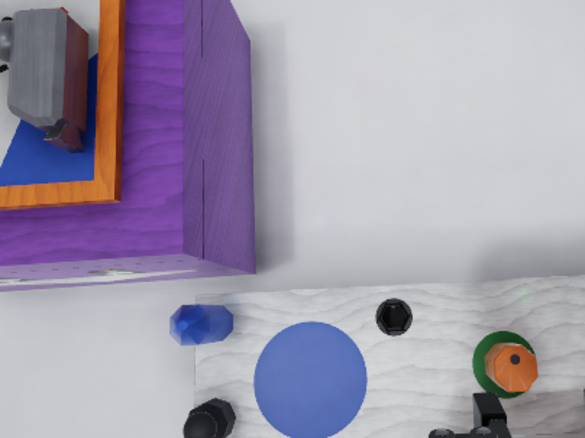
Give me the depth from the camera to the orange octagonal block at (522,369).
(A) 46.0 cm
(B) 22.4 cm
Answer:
B
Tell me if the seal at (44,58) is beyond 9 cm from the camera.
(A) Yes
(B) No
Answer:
A
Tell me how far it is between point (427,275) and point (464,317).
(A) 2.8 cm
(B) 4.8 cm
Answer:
B
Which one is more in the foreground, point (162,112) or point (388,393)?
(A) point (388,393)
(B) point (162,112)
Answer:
B
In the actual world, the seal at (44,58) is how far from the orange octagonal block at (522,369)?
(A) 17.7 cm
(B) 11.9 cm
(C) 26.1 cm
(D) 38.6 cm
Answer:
A
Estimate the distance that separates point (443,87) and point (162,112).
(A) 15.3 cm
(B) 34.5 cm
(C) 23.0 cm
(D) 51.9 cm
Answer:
A
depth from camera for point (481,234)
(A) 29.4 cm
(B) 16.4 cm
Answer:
A
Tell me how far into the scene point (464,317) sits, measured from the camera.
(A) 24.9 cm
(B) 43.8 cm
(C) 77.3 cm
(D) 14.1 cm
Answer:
A
